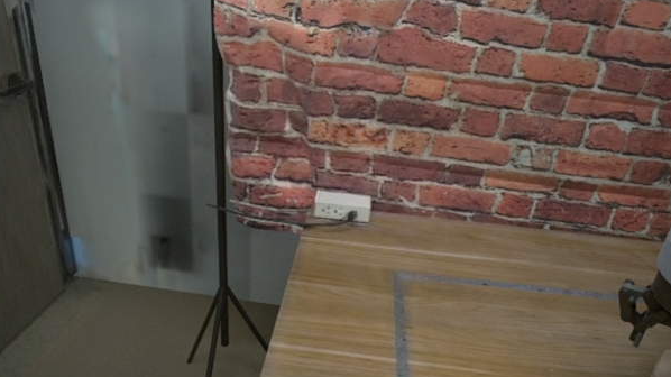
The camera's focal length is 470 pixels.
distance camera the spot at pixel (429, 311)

0.89 metres or so.

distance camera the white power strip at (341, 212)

1.17 metres or so.

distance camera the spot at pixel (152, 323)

2.01 metres or so.

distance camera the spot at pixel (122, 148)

1.96 metres or so.

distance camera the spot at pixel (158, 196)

2.03 metres or so.

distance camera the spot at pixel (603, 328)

0.89 metres or so.

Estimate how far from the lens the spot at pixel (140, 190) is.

The depth is 2.03 metres.

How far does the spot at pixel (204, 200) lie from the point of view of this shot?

2.01 metres from the camera.

